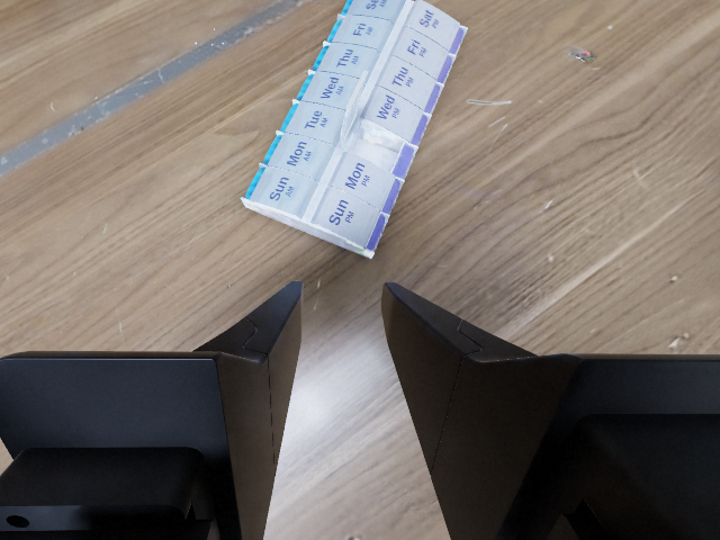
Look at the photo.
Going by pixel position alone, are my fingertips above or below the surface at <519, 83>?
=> below
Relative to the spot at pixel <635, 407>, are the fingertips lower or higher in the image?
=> higher
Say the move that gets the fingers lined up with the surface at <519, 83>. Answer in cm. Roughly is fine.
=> right: 18 centimetres and up: 9 centimetres
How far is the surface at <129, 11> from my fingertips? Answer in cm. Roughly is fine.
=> 38 centimetres
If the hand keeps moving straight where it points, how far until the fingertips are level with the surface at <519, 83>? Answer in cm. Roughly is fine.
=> 23 centimetres
